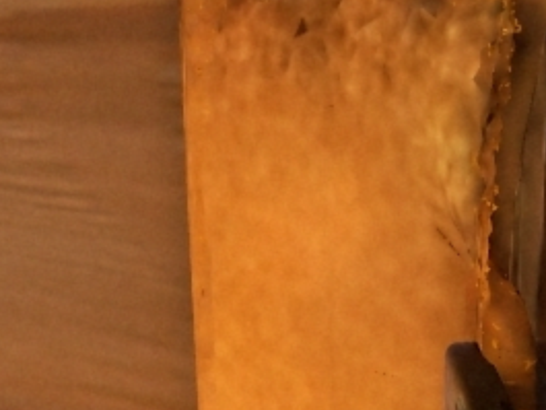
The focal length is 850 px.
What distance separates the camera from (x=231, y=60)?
19.5cm

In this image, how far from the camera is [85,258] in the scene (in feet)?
0.80

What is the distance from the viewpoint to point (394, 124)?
165 millimetres

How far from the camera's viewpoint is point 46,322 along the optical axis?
0.842ft

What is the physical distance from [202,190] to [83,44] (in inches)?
2.11

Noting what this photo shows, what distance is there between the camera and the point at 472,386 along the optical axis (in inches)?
5.48

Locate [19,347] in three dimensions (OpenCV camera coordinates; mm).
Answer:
(-78, 44, 265)

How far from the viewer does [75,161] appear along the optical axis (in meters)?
0.24

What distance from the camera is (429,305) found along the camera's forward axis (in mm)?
173

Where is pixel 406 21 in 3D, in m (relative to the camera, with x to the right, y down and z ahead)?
(0.025, -0.033, 0.160)

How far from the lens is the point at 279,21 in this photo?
187 millimetres

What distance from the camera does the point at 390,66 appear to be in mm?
164

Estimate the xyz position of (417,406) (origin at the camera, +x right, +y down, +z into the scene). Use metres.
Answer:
(0.031, 0.043, 0.179)

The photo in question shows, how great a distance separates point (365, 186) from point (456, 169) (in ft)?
0.08
